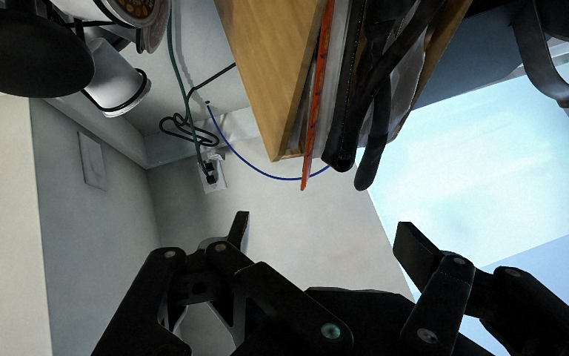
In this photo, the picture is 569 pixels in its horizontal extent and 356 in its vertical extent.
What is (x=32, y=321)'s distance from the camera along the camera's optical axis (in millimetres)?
363

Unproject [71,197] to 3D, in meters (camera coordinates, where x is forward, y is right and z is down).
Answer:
(0.481, -0.372, 0.034)

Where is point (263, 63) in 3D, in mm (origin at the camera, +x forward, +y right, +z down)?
(240, -18, -100)

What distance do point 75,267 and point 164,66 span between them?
0.451 m

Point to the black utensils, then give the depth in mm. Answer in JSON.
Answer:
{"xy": [342, 153], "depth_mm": 260}

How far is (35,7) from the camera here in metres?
0.177

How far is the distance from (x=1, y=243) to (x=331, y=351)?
525 mm

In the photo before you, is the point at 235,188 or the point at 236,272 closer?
the point at 236,272

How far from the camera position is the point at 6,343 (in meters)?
0.356

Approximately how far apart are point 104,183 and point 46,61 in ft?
1.644

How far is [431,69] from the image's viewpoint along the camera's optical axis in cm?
28.0

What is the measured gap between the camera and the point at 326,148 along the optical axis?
27.0cm

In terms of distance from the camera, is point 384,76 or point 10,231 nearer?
point 384,76

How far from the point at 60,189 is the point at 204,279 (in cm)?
49.2

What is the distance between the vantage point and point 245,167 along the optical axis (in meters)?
0.880

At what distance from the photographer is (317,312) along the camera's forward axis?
0.252ft

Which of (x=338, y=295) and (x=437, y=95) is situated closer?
(x=338, y=295)

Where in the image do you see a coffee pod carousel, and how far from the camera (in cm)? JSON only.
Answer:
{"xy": [52, 73], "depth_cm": 17.1}

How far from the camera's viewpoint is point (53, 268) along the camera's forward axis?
39.6 cm
